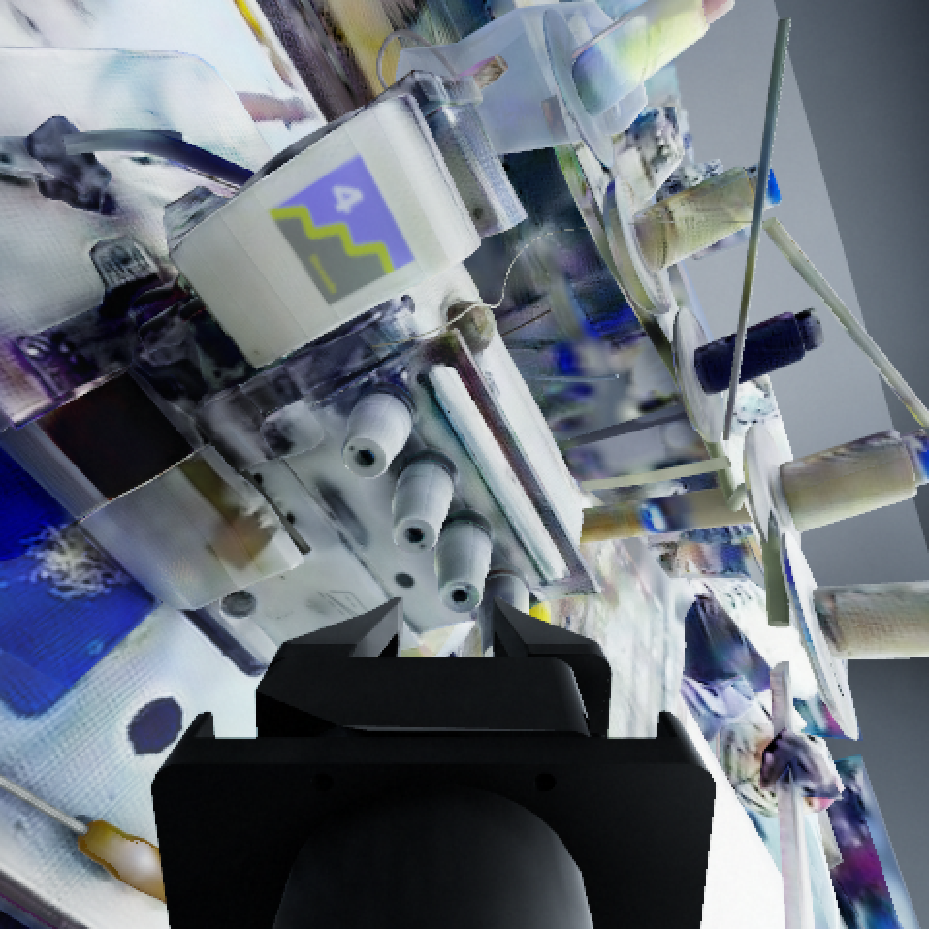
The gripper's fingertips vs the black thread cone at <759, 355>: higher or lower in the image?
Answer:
lower
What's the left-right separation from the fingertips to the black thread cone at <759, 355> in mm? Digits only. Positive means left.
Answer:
-286
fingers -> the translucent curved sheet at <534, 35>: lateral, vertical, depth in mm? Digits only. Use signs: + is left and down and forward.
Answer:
(-64, -332, +275)
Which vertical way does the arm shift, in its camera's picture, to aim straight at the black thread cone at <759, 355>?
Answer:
up
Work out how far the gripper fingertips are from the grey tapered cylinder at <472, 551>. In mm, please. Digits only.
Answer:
25
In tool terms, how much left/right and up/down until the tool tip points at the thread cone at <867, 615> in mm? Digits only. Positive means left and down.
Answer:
(-271, +78)
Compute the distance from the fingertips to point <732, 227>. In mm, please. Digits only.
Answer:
412
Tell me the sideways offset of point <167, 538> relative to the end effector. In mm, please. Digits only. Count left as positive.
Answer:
+132
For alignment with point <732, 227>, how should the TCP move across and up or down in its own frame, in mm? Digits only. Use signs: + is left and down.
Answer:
(-237, -189)
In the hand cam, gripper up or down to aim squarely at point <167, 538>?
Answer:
up
